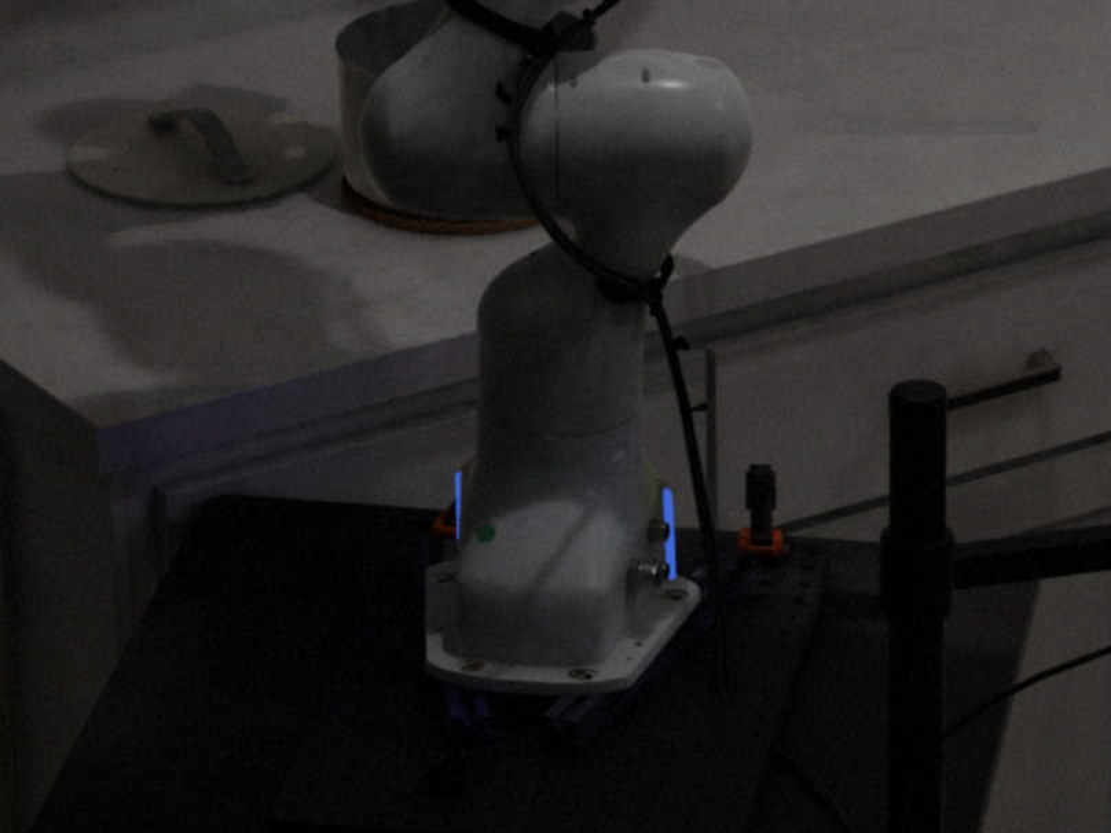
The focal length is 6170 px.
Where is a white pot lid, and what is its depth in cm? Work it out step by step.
Pixel: (268, 162)
Edges: (68, 154), (332, 154)
Span in pixels = 332 - 68 = 264 px
Actual span ≈ 20.3 cm
Distance = focal length * actual span / span in pixels = 6170 * 20.3 / 264 = 474.4 cm
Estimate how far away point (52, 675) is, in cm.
452.8
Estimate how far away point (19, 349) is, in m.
4.422
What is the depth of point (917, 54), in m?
4.971
